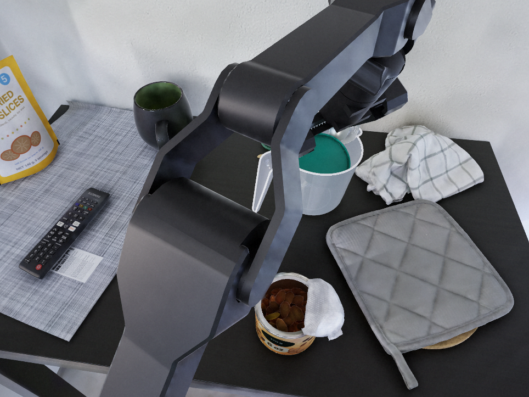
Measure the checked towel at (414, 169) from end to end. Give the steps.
True span ≈ 15.1 cm
Edges: (385, 141), (444, 198)
Apparent span = sqrt((444 - 385)^2 + (198 - 141)^2) = 82 px
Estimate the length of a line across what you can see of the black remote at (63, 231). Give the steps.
True span ≈ 16.4 cm
Edges: (28, 273), (99, 190)
Apparent span = sqrt((99 - 28)^2 + (273 - 190)^2) = 109 px
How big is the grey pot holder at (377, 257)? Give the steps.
True span ≈ 20.8 cm
Edges: (379, 209), (456, 335)
Apparent span = sqrt((456 - 379)^2 + (335 - 209)^2) = 148 px
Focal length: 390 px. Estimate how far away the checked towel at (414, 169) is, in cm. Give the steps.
Depth = focal length * true span / apparent span = 390 * 15.1 / 82 = 71.8 cm
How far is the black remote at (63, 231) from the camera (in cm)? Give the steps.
Depth = focal length * true span / apparent span = 390 * 16.4 / 109 = 58.7 cm
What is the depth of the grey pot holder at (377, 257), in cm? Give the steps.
Depth = focal length * true span / apparent span = 390 * 20.8 / 148 = 54.8 cm
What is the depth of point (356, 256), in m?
0.57
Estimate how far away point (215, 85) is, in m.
0.21
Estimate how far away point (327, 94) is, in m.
0.24
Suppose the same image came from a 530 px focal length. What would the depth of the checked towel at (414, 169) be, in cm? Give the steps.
Depth = focal length * true span / apparent span = 530 * 15.1 / 82 = 97.6 cm
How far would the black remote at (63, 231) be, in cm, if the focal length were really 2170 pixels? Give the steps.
Depth = focal length * true span / apparent span = 2170 * 16.4 / 109 = 326.5 cm
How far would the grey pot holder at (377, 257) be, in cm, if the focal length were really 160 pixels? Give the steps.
Depth = focal length * true span / apparent span = 160 * 20.8 / 148 = 22.5 cm
